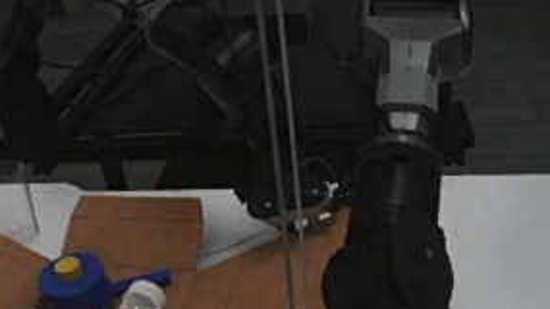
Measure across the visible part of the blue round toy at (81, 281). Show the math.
Real span ~ 7.0 cm
Edge pixels: (40, 292), (105, 275)
Span in the image = sqrt((105 - 40)**2 + (292 - 275)**2) = 67 px
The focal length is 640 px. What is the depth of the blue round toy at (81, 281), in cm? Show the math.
Distance = focal length * real span / span in the image = 640 * 7.0 / 67 = 66.9 cm
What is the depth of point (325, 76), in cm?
112.7
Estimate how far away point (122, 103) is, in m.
1.13
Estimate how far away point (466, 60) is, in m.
0.49
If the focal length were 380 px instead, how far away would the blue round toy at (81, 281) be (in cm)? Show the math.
Distance = focal length * real span / span in the image = 380 * 7.0 / 67 = 39.7 cm
